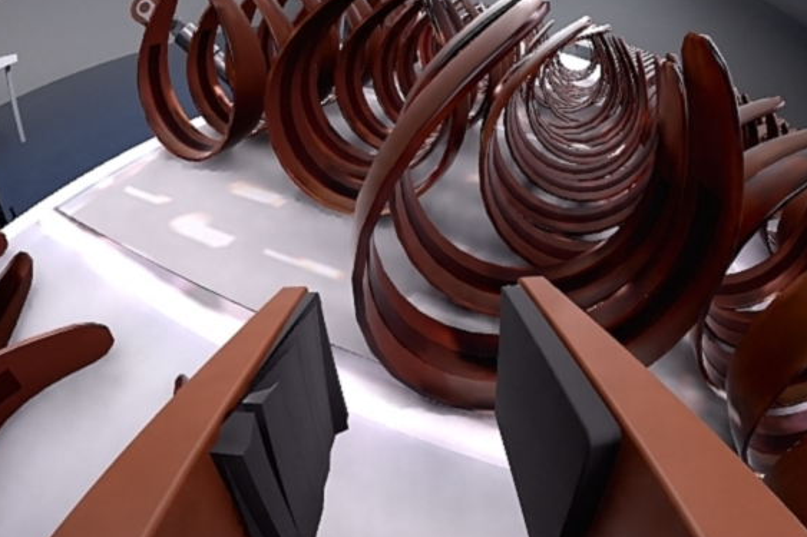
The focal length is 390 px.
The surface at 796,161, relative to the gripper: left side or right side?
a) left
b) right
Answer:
b
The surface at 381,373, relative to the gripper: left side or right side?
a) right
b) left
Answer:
b
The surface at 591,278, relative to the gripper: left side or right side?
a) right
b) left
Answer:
a
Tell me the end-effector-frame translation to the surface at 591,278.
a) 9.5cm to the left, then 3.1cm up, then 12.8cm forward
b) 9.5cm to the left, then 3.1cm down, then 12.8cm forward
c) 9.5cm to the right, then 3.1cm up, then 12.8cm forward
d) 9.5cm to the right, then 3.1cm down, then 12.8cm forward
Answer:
d
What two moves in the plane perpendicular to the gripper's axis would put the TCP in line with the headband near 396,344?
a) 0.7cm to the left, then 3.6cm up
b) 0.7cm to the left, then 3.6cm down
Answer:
b
